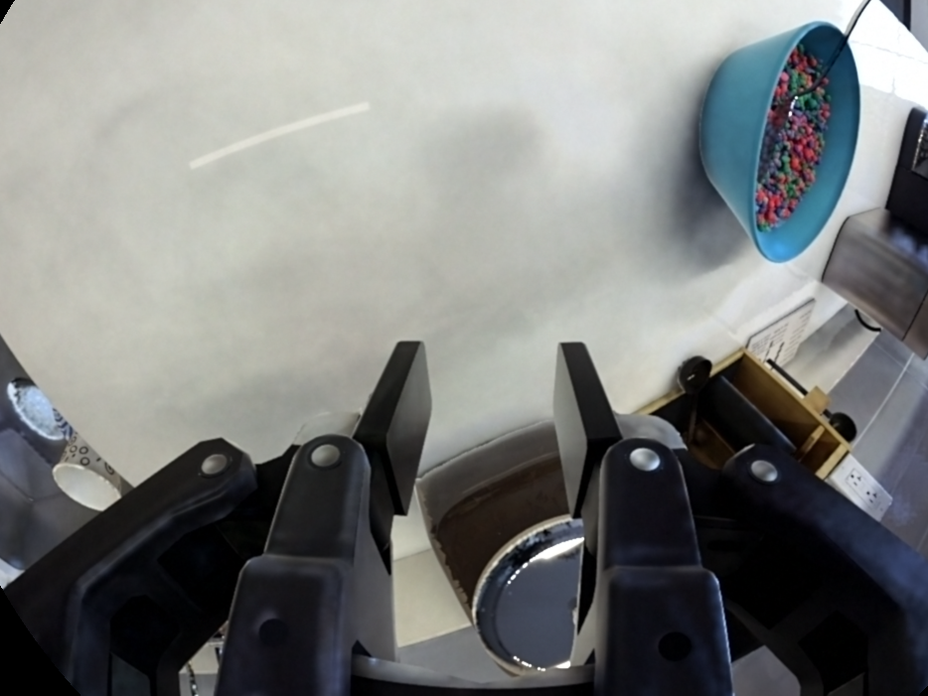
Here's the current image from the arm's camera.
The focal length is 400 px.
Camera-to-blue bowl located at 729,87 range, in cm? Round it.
From the viewpoint of this photo, the blue bowl located at 729,87 is 18 cm away.
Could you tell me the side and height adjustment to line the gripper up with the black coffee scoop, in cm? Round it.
To aim the arm at the black coffee scoop, jog it 22 cm right and 17 cm down.
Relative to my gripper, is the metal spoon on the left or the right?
In this image, the metal spoon sits on the gripper's right.
